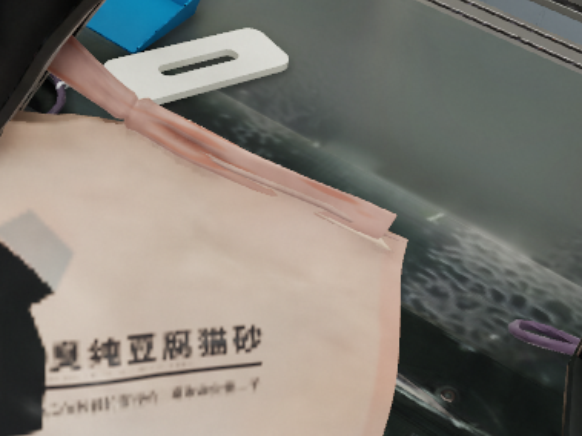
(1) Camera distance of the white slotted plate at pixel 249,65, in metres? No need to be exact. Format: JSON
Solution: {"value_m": 0.82}
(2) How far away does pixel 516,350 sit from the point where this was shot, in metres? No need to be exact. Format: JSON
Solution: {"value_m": 0.62}
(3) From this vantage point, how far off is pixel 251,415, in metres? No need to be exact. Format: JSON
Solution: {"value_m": 0.33}
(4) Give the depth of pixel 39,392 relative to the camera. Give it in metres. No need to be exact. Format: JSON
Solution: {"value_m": 0.30}
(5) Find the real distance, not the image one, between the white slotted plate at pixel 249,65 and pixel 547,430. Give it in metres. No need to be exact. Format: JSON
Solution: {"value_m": 0.42}
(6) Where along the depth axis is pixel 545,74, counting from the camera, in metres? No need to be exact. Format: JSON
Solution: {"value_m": 0.90}
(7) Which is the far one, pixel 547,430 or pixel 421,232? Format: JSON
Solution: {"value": "pixel 421,232"}
